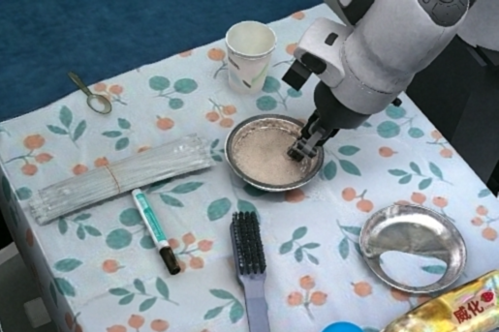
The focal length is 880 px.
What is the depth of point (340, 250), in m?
1.144
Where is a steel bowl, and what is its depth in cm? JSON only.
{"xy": [266, 121], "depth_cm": 122.6}
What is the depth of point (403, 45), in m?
0.923
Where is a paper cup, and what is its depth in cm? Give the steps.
Position in the image: (243, 34)
Edges: (225, 40), (277, 40)
Apparent size = 277 - 225 = 52 px
Real size: about 7.3 cm
Distance from the camera = focal length * real size / apparent size = 880 * 7.3 / 52 = 123.5 cm
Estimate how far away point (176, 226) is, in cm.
115.9
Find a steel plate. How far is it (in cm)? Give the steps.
Position in the image: (412, 229)
Edges: (360, 248), (465, 248)
Apparent size = 465 - 360 = 105 px
Real size: about 13.6 cm
Distance from the camera = focal length * real size / apparent size = 880 * 13.6 / 105 = 114.0 cm
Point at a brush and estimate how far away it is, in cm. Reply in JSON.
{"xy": [256, 270], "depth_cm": 109.7}
